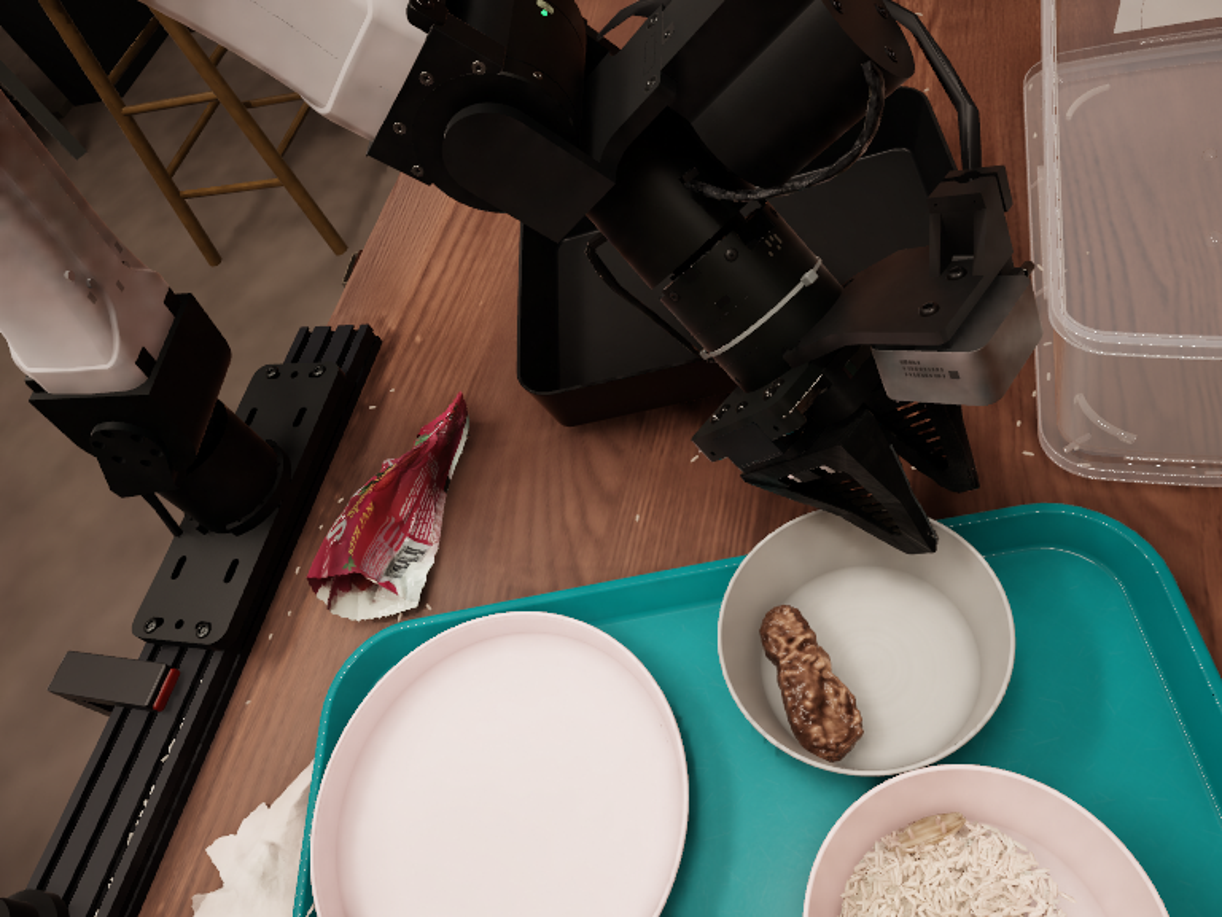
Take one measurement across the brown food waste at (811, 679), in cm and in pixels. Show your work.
Physical size ≈ 7.2 cm
Endpoints: (785, 604), (839, 760)
Apparent size = √((839 − 785)² + (760 − 604)²) = 165 px
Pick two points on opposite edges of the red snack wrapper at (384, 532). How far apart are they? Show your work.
Physical size ≈ 13.5 cm
Endpoints: (350, 618), (428, 423)
Apparent size = √((428 − 350)² + (618 − 423)²) = 210 px
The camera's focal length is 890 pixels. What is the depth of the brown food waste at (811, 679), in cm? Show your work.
Depth = focal length × physical size / apparent size = 890 × 7.2 / 165 = 38.8 cm
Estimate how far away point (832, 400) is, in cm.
32.9
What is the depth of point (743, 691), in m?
0.38
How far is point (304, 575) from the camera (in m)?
0.55
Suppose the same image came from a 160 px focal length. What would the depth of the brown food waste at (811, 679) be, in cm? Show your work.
Depth = focal length × physical size / apparent size = 160 × 7.2 / 165 = 7.0 cm
